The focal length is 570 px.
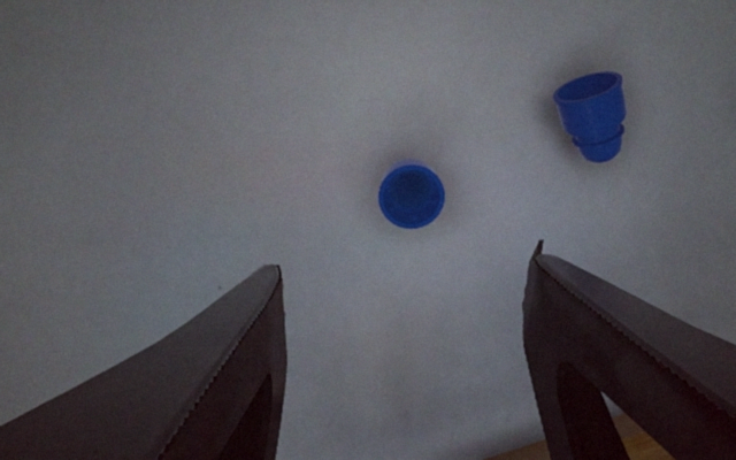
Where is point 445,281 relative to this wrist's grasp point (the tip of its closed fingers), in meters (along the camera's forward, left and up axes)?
(0.073, -0.017, -0.005)

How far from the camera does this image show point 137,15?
0.15 m

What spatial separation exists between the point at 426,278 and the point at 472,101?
53 mm

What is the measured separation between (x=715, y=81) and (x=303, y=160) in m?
0.11

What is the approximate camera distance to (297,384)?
18.3cm

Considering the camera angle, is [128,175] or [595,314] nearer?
[595,314]

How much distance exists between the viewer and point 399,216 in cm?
14.6

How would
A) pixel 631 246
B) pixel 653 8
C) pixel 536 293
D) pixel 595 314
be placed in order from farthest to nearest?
pixel 631 246
pixel 653 8
pixel 536 293
pixel 595 314

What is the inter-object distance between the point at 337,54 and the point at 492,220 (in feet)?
0.21

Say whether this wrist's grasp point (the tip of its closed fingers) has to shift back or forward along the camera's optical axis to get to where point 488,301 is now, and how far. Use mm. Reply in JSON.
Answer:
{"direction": "forward", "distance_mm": 75}

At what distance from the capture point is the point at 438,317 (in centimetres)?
17.4

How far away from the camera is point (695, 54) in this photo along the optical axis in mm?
147

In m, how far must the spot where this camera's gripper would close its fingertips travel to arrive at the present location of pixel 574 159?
0.08

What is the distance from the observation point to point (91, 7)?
0.15 m

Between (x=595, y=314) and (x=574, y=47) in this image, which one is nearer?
(x=595, y=314)

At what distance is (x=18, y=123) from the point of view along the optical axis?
0.515 ft

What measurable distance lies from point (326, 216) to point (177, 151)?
45mm

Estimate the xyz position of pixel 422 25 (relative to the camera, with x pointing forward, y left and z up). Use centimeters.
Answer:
(14.6, -1.4, 5.2)

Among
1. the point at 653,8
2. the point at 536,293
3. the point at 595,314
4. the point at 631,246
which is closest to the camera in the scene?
the point at 595,314

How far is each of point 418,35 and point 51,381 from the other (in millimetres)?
156

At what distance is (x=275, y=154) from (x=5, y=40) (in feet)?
0.25

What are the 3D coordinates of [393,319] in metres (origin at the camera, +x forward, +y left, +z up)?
(0.175, -0.008, -0.027)

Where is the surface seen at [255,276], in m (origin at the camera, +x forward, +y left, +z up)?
(0.086, 0.017, -0.007)

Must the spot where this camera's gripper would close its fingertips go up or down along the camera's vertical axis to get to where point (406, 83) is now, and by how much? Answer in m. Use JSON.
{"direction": "up", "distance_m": 0.049}

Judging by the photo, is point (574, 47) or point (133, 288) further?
point (133, 288)

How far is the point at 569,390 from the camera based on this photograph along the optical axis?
0.275 feet

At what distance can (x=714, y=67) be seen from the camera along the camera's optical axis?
5.83 inches
